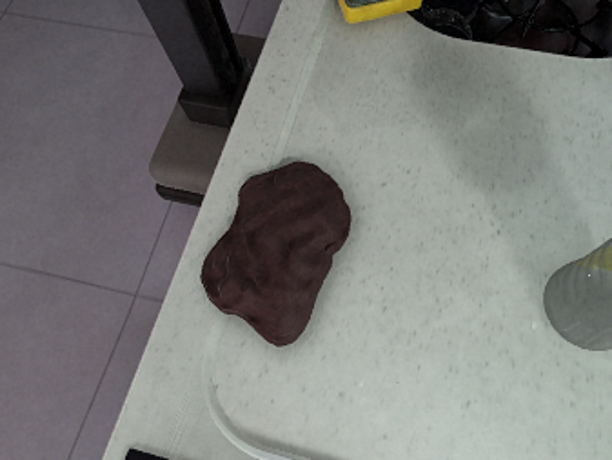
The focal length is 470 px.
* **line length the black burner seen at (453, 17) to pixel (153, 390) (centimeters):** 52
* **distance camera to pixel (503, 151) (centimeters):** 38
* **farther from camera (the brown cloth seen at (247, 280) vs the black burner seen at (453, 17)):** black burner
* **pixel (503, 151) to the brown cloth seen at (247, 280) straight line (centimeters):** 24
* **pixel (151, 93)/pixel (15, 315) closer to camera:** pixel (15, 315)
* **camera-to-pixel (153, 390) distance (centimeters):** 34
